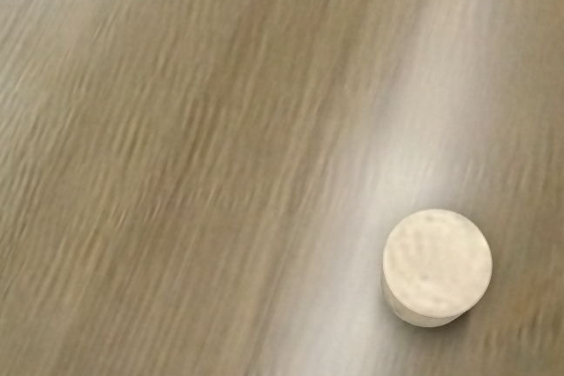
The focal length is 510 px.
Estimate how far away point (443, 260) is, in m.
0.14
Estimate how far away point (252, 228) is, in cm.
17.4
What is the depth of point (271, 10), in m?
0.20
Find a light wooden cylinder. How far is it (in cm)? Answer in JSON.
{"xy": [431, 265], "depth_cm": 13.6}
